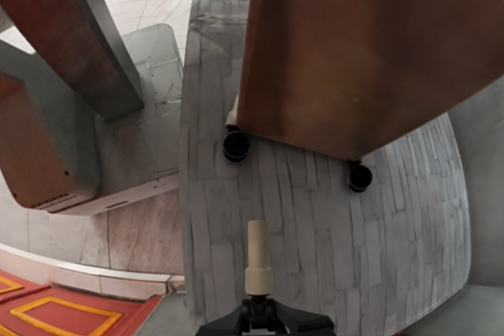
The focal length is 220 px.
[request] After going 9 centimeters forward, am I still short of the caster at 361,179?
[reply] No.
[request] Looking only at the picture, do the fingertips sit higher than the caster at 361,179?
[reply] No.
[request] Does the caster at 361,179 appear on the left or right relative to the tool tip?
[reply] right
